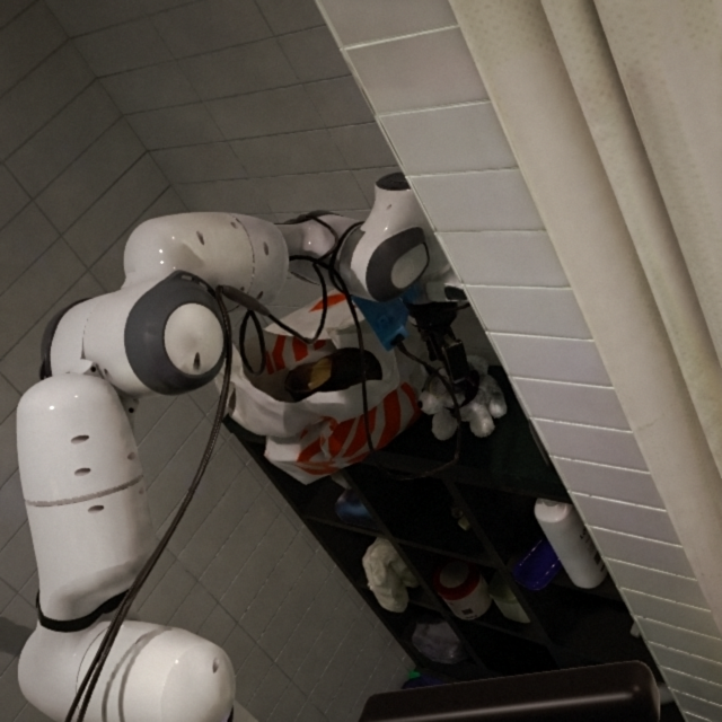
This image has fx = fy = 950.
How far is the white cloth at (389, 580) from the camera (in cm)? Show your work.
Physical size ≈ 14.5 cm
Edges: (367, 549), (407, 604)
Apparent size = √((407 - 367)² + (604 - 549)²) = 68 px
Depth = focal length × physical size / apparent size = 950 × 14.5 / 68 = 202.6 cm
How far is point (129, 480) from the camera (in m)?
0.881
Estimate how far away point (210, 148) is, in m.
1.562
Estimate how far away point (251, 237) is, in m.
1.010
